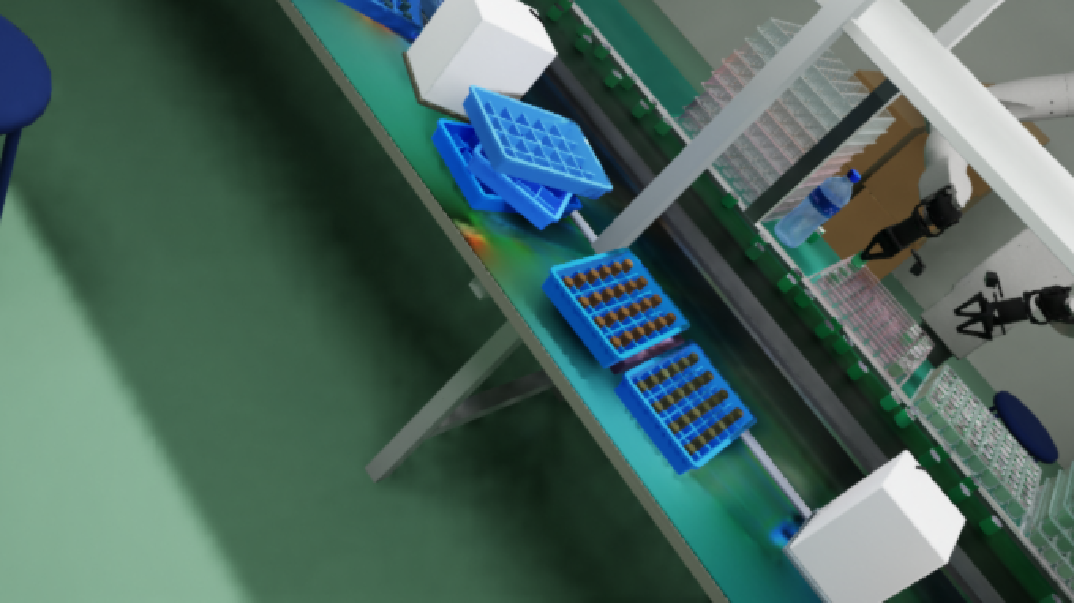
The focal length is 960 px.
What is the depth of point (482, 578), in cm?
202.7
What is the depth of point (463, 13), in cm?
155.9
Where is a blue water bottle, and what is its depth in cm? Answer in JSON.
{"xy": [834, 196], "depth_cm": 219.8}
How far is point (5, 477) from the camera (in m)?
1.533
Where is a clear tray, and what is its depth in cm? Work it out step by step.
Pixel: (889, 319)
Edge pixels: (828, 266), (917, 368)
Span in the image = sqrt((917 - 828)**2 + (368 - 266)**2) = 135 px
Actual span ~ 30.6 cm
Depth = focal length * actual span / span in the image = 960 * 30.6 / 135 = 217.6 cm
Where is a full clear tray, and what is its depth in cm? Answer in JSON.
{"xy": [973, 460], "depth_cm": 207.8}
